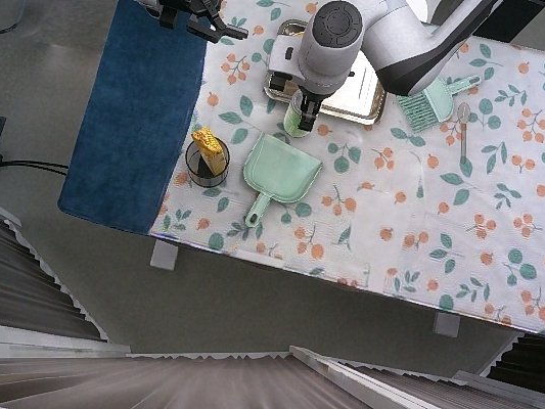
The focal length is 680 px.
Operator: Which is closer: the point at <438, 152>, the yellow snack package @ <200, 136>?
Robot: The yellow snack package @ <200, 136>.
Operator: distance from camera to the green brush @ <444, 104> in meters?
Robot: 1.44 meters.
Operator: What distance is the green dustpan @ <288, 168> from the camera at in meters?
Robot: 1.39 meters.
